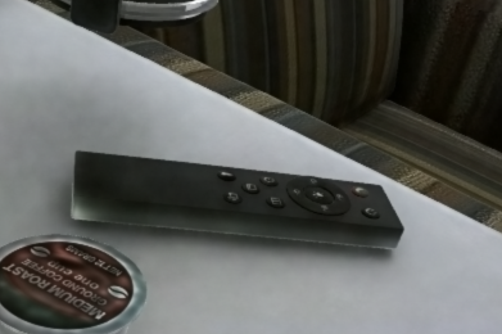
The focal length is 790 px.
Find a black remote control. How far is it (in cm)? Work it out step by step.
Position in the image: (357, 217)
Endpoints: (72, 184), (399, 217)
Span in pixels = sqrt((399 - 72)^2 + (217 - 184)^2) = 329 px
Real span ≈ 15.0 cm
Distance from the camera = focal length * real span / span in pixels = 790 * 15.0 / 329 = 36.0 cm
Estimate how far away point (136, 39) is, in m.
0.66
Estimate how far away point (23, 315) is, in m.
0.22
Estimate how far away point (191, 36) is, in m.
0.74
